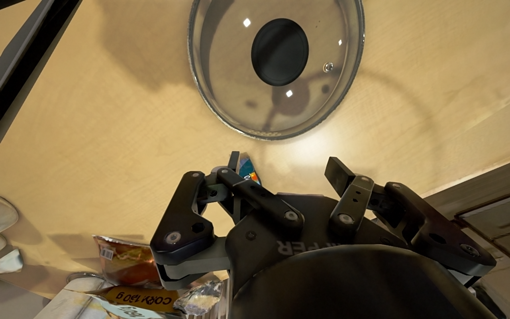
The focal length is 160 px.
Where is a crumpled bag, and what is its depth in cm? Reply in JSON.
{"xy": [201, 300], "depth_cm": 40.4}
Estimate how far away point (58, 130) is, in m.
0.272
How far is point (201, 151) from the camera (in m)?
0.287
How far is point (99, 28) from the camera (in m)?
0.209
